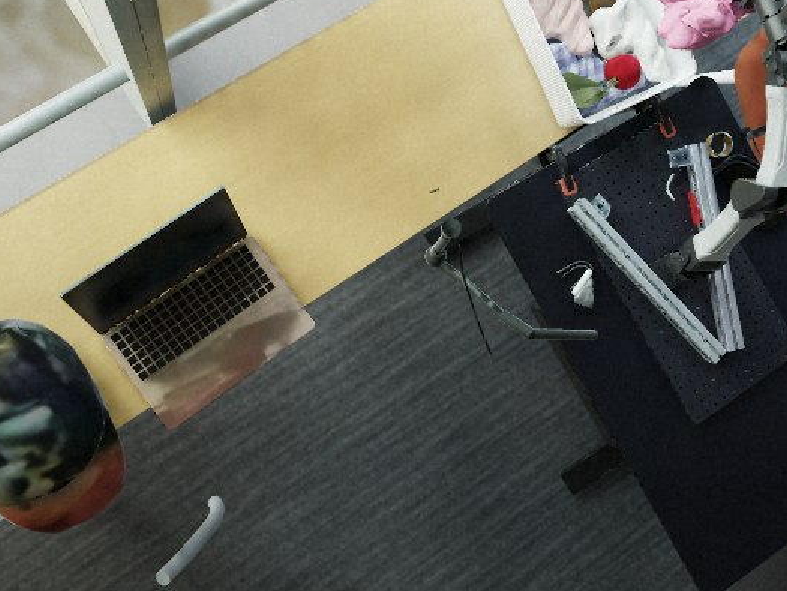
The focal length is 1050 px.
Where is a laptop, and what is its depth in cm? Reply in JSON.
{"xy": [228, 342], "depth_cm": 204.3}
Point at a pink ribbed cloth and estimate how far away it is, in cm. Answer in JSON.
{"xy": [565, 17], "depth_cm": 222.6}
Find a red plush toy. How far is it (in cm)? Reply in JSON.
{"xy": [627, 69], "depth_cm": 220.8}
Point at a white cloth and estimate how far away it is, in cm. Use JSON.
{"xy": [612, 18], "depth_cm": 224.4}
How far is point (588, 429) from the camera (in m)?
3.033
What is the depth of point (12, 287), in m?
1.955
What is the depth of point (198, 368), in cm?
202.3
